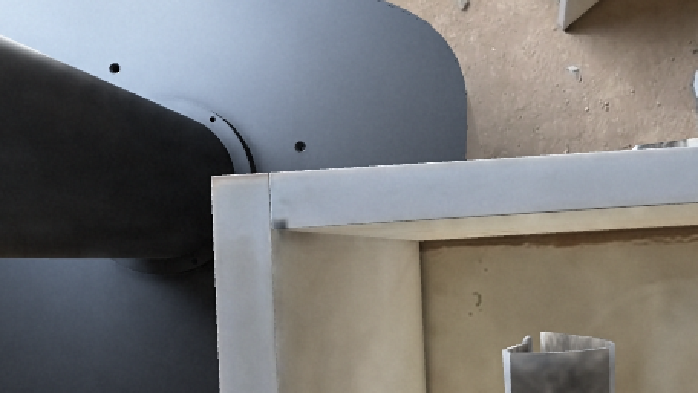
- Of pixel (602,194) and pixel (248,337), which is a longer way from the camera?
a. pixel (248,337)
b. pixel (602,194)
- a
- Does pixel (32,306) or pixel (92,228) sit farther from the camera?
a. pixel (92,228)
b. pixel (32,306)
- b
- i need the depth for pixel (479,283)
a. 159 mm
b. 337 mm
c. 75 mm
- b
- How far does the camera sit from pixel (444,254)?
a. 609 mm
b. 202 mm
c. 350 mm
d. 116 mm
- c
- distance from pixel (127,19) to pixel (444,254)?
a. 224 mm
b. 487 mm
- b
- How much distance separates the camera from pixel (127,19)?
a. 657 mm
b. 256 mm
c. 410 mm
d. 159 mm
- a
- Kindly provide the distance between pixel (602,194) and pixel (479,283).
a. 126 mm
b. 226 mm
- b
